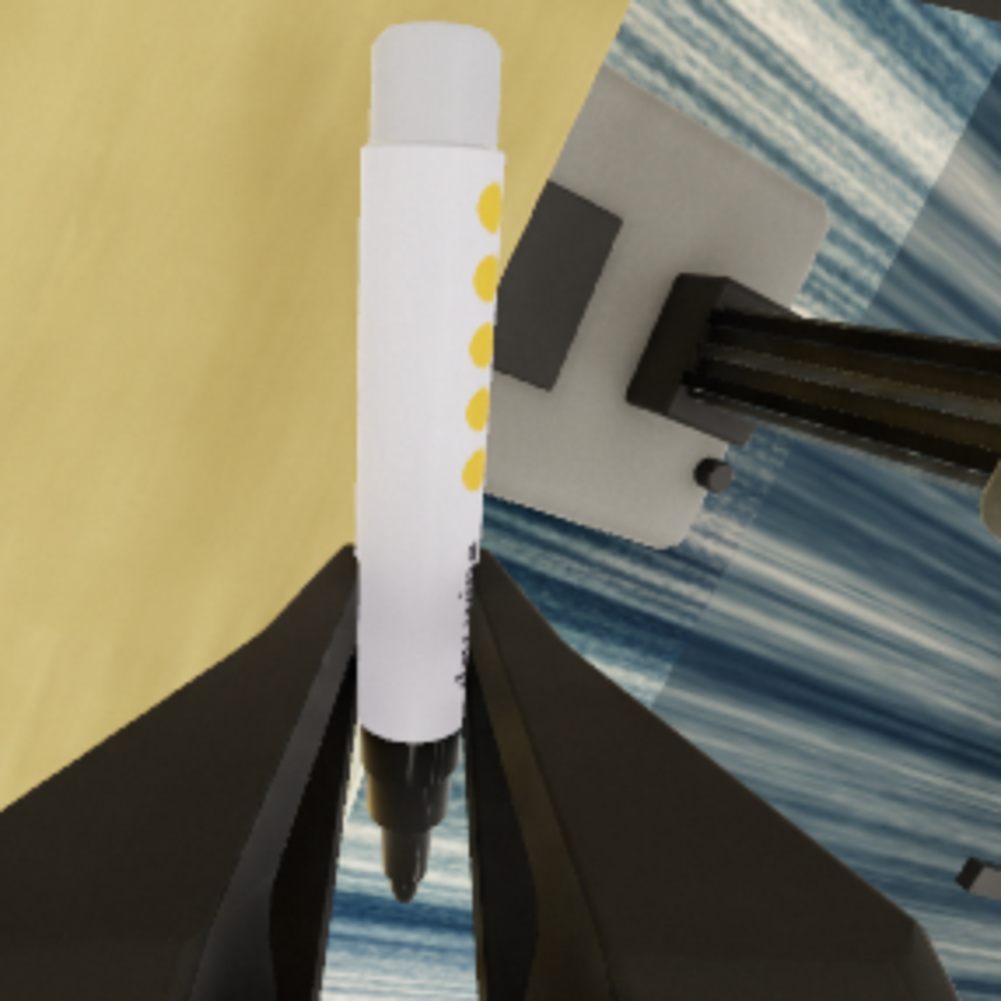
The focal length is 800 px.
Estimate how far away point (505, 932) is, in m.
0.09
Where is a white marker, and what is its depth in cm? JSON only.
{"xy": [418, 400], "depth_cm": 9.4}
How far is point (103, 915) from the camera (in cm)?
4.3
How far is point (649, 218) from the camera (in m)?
0.87
